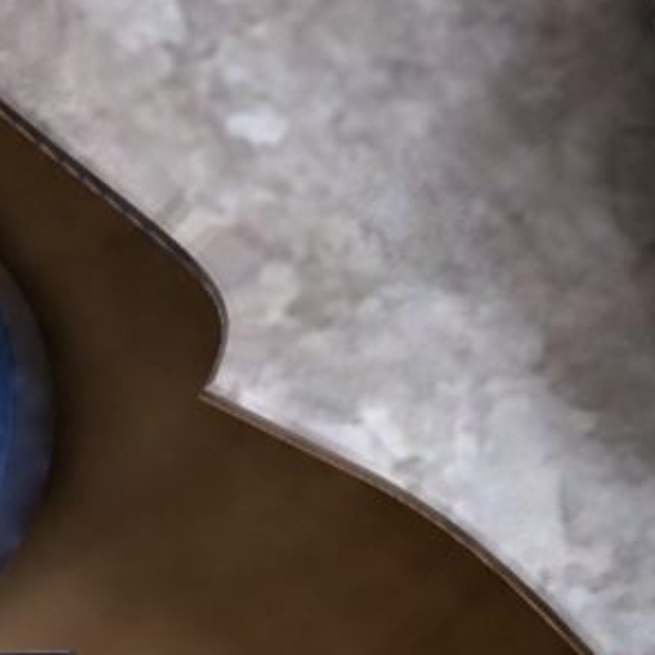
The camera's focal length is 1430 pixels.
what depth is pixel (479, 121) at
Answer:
8.0 inches
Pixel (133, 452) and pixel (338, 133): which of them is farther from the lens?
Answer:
Pixel (133, 452)
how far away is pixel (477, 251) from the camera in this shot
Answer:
7.8 inches
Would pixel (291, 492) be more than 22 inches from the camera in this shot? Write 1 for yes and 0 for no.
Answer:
0
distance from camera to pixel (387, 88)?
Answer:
8.1 inches
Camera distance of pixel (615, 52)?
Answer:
7.9 inches
